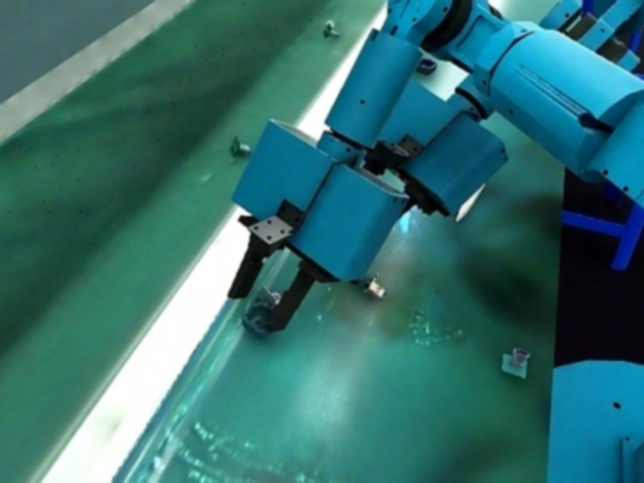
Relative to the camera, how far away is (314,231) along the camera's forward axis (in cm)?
53.9

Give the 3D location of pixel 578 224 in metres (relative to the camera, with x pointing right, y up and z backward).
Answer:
(0.719, 0.047, -1.832)

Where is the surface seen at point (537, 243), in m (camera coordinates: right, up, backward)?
(0.254, -0.002, -0.769)

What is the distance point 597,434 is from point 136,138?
90.3cm

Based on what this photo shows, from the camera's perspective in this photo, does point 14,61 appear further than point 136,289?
Yes

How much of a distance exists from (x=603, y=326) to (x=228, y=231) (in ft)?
4.346

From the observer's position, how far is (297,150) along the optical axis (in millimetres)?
549

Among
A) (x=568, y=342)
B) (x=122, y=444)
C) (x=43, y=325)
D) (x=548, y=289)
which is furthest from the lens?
(x=568, y=342)

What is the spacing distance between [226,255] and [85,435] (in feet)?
0.797

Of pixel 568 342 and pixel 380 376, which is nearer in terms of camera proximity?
pixel 380 376

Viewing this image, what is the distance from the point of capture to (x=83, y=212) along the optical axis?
0.715 metres

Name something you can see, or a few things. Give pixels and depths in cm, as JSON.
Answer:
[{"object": "dark square housing", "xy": [262, 314], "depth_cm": 62.7}]

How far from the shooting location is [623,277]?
1865 mm

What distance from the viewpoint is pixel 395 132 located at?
2.261 ft

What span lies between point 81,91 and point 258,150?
465 millimetres

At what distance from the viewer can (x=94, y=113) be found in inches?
34.11

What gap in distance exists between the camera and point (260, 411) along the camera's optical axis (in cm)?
55.2

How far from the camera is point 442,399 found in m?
0.587
